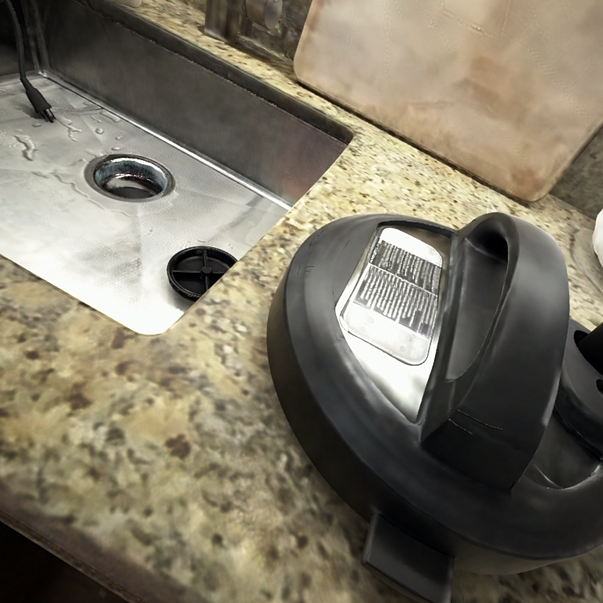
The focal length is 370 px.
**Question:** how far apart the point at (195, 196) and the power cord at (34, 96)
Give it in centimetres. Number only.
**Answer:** 25.8

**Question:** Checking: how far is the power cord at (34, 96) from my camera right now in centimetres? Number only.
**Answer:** 51.0

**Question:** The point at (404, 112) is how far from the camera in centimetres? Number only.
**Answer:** 47.6

